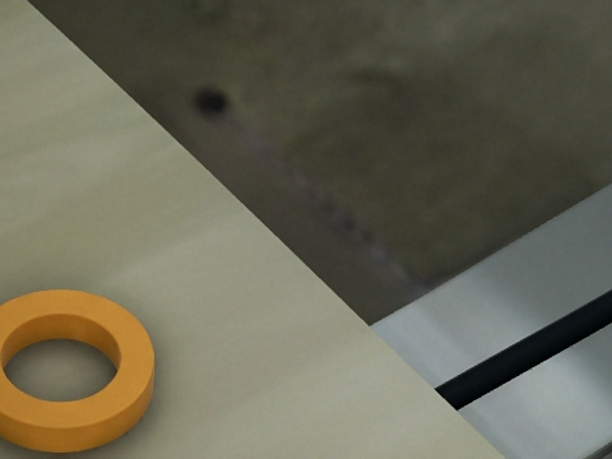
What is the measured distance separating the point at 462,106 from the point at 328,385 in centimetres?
116.9

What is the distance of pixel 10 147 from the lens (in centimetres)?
76.8

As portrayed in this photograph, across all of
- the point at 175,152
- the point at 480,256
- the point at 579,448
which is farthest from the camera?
the point at 480,256

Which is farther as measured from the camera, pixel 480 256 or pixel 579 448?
pixel 480 256

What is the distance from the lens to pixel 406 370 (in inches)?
28.52

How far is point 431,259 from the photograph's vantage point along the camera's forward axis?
1.788 metres

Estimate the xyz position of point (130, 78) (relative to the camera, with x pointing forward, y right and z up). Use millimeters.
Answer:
(1879, -105, 91)

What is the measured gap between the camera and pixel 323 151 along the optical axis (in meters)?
1.845

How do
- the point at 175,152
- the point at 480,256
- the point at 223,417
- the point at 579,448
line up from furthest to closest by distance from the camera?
1. the point at 480,256
2. the point at 579,448
3. the point at 175,152
4. the point at 223,417

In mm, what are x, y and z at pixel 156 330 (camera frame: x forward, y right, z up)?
(728, -35, -24)

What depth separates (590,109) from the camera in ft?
6.187

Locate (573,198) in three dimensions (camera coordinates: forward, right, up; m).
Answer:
(1.831, 0.157, 0.018)

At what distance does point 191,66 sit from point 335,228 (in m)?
0.158

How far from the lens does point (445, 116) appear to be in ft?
6.144

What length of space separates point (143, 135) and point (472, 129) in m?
1.102

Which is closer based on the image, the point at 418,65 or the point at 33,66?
the point at 33,66

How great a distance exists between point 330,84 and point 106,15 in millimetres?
147

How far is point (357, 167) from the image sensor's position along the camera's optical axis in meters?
1.837

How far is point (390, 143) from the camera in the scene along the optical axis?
185.3cm

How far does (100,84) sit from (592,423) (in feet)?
3.041

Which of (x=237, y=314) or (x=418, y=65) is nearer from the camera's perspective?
(x=237, y=314)

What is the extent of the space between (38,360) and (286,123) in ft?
3.758

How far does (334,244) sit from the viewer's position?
5.877ft
